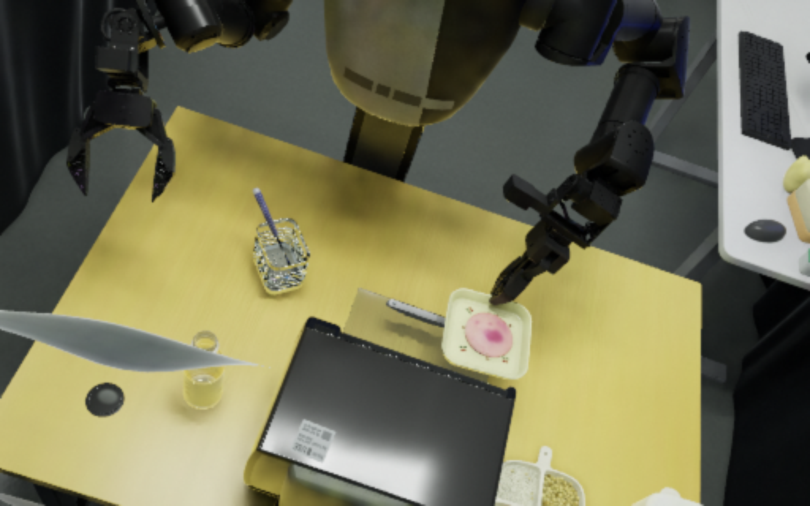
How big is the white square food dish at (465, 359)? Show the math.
Physical size ≈ 15.6 cm
Edge pixels: (444, 322), (529, 345)
Apparent size = √((529 - 444)² + (345 - 322)²) = 88 px
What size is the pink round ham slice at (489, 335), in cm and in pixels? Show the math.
Physical size ≈ 8.6 cm
Edge pixels: (465, 335), (512, 335)
Apparent size = 512 - 465 = 47 px
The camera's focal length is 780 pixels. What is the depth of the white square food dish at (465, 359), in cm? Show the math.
Depth = focal length × physical size / apparent size = 780 × 15.6 / 88 = 138.3 cm
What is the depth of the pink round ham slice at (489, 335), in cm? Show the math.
Depth = focal length × physical size / apparent size = 780 × 8.6 / 47 = 142.7 cm
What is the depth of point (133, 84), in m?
1.169
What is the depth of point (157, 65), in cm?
264.6
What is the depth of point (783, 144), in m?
2.010
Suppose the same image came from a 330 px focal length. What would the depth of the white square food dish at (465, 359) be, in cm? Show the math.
Depth = focal length × physical size / apparent size = 330 × 15.6 / 88 = 58.5 cm
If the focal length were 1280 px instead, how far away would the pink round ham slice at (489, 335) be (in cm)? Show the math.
Depth = focal length × physical size / apparent size = 1280 × 8.6 / 47 = 234.2 cm
